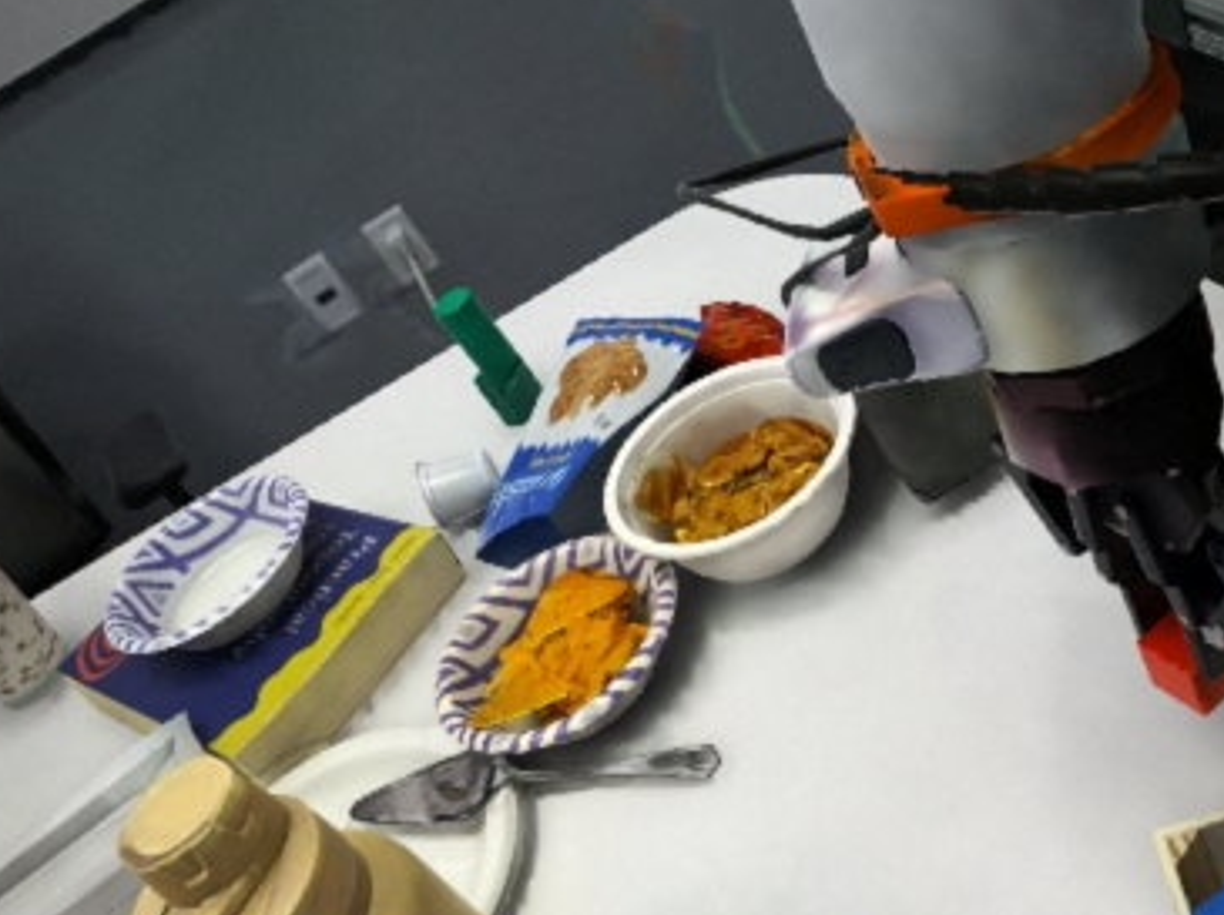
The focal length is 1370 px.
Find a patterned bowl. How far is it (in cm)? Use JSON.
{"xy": [196, 588], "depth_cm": 92.9}
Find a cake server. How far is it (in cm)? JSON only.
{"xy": [444, 796], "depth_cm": 73.5}
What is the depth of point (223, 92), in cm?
192.0
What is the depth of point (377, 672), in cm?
84.7
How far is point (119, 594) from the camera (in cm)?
89.2
